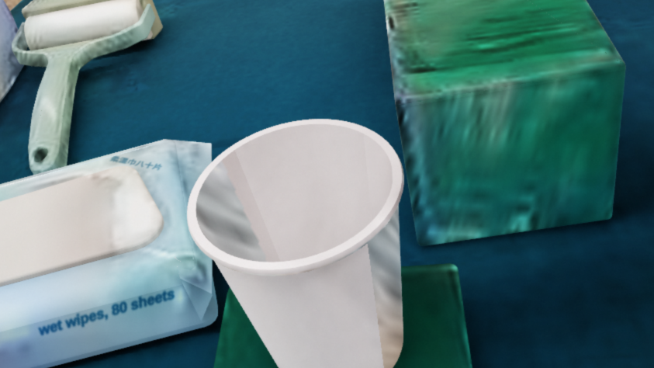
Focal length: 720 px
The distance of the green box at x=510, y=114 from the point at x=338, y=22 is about 0.278 meters.
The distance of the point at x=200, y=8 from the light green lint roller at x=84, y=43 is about 0.117 meters.
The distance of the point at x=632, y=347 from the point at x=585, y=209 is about 0.075 meters.
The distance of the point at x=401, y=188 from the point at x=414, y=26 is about 0.152 meters.
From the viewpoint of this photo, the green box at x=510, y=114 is 0.318 meters away.
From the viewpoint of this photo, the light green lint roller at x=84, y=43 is 0.560 meters away.
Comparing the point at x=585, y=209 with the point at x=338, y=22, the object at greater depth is the point at x=338, y=22.
